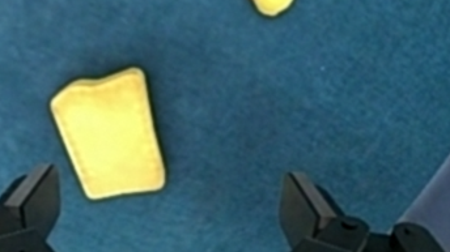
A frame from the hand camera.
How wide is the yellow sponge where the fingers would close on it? Approx. 7.3 centimetres.
